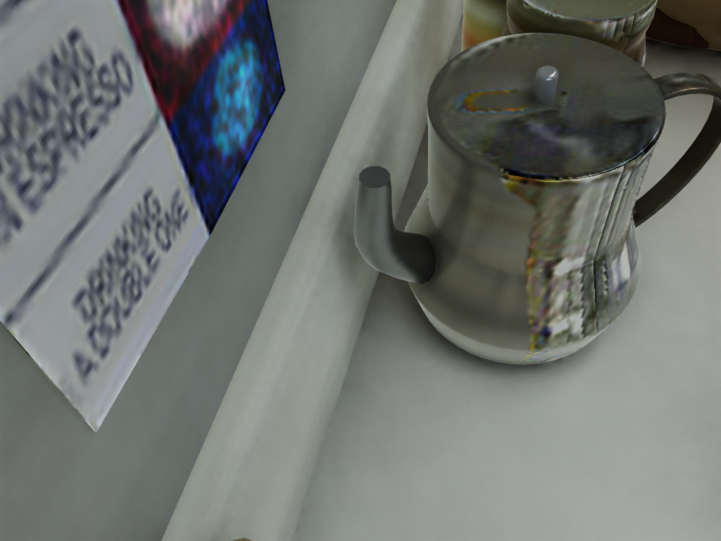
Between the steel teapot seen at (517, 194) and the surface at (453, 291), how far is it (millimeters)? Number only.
70

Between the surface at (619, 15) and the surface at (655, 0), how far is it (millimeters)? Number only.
24

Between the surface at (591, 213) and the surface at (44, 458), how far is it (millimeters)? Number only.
202

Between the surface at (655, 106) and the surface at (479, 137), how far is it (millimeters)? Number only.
69

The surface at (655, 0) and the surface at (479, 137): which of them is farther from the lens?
surface at (655, 0)

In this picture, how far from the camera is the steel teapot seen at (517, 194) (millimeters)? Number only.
247

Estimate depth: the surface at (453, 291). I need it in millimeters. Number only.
303

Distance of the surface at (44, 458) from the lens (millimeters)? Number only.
140

